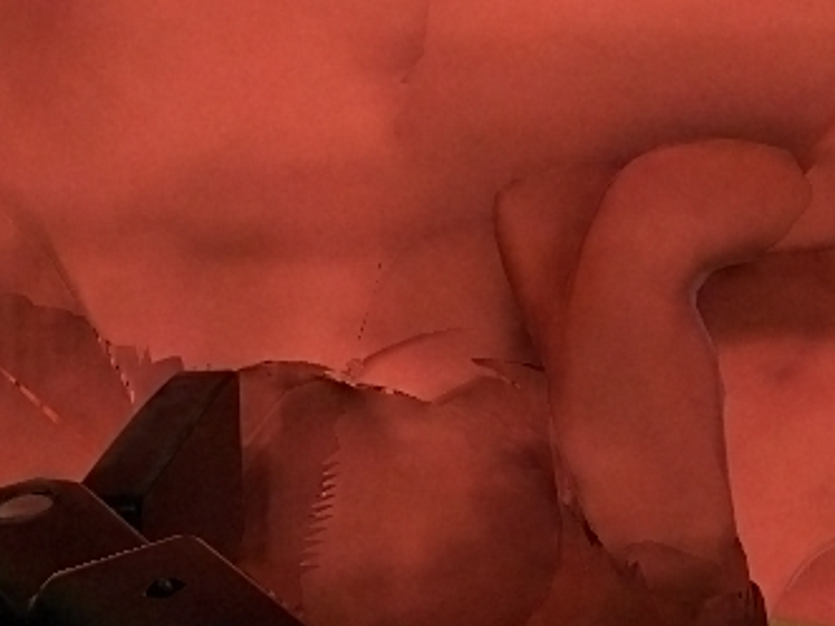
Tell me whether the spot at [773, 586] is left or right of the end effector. right
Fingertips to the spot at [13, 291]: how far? approx. 83 millimetres
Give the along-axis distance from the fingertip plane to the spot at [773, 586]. approx. 56 millimetres
